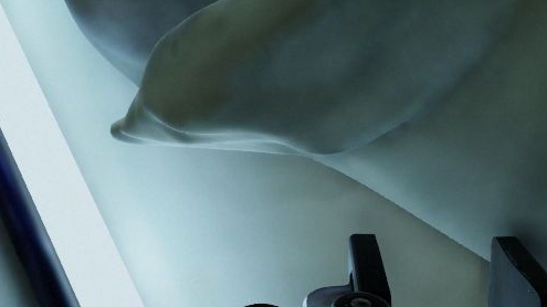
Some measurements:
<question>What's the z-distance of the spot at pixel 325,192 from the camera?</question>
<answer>It's 0.217 m away.</answer>
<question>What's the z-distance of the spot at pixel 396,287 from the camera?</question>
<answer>It's 0.203 m away.</answer>
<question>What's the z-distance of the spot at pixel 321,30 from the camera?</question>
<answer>It's 0.131 m away.</answer>
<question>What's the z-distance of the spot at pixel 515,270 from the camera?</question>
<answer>It's 0.140 m away.</answer>
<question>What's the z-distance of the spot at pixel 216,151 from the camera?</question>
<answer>It's 0.256 m away.</answer>
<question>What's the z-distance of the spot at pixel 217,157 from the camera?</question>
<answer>It's 0.257 m away.</answer>
